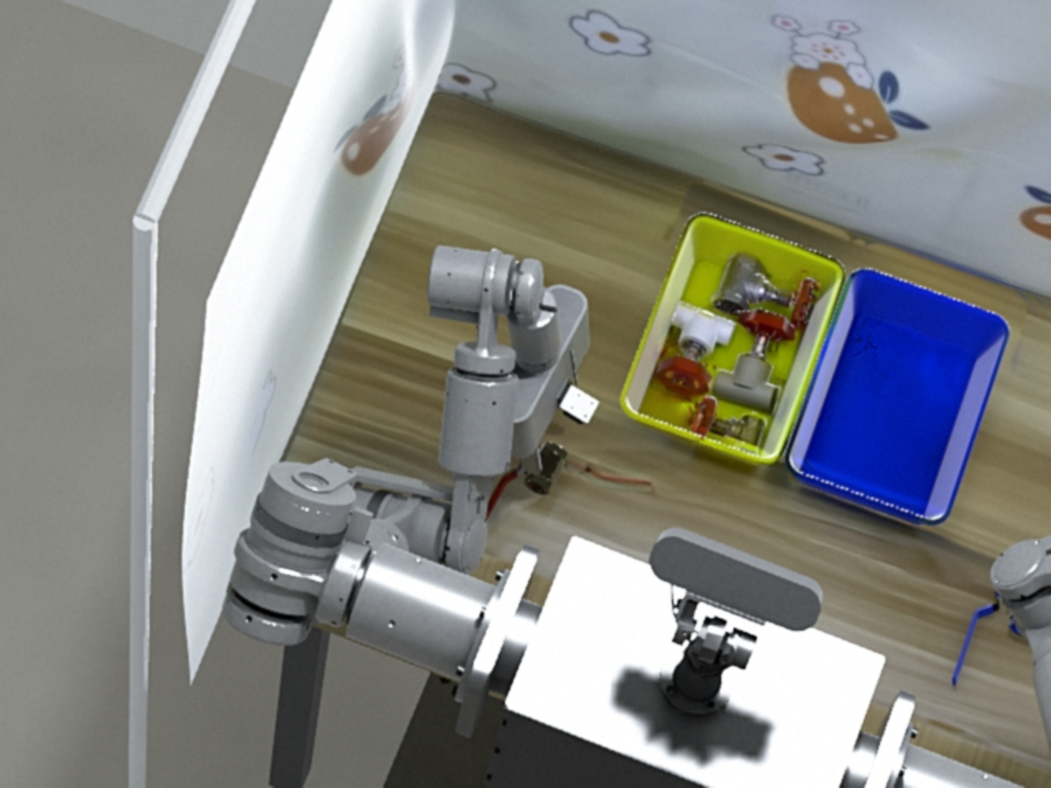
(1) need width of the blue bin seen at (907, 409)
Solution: 0.18 m
